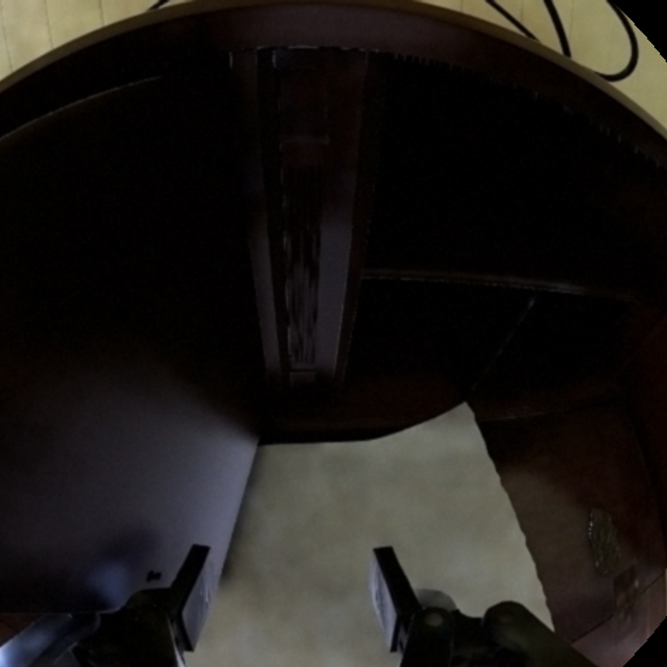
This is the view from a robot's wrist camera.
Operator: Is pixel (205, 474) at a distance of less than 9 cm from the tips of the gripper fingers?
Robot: yes
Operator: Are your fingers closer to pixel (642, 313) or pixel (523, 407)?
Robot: pixel (523, 407)
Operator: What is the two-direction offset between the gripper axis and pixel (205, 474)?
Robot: 3.9 cm left, 2.7 cm up
